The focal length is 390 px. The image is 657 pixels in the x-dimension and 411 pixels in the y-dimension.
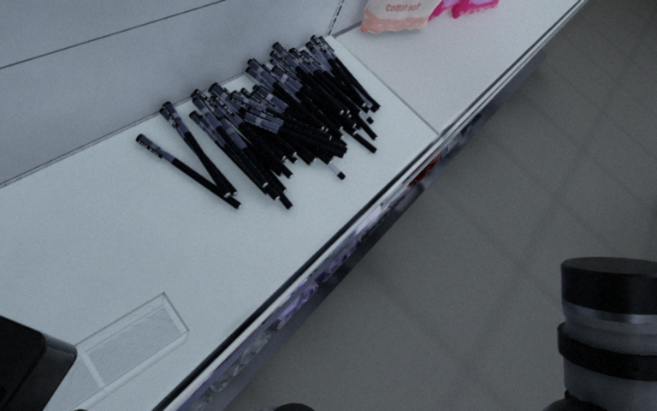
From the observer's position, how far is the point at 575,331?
0.998 ft

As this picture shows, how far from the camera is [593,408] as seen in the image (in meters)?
0.262

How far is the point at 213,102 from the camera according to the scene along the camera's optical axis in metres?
0.513

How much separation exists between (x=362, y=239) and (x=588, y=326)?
1.007 meters

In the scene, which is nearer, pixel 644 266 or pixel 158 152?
pixel 644 266

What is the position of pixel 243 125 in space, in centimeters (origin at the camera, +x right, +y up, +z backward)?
(-11.1, 10.5, -50.5)

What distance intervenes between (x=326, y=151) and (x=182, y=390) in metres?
0.334

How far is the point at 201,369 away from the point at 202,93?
340 mm

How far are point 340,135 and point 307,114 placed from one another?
0.188 ft

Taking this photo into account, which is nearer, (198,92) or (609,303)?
(609,303)

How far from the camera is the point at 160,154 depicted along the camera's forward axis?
0.464 metres

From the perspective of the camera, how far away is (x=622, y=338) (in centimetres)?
27.7

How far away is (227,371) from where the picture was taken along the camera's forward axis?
36.73 inches

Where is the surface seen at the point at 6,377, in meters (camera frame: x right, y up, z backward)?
(-0.096, -0.051, -0.115)

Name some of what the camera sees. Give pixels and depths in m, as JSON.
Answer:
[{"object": "black pen", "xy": [256, 68], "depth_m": 0.563}]

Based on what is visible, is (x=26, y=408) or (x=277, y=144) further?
(x=277, y=144)

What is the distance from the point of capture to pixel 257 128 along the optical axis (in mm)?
542

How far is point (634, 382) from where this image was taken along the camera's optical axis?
0.896 ft
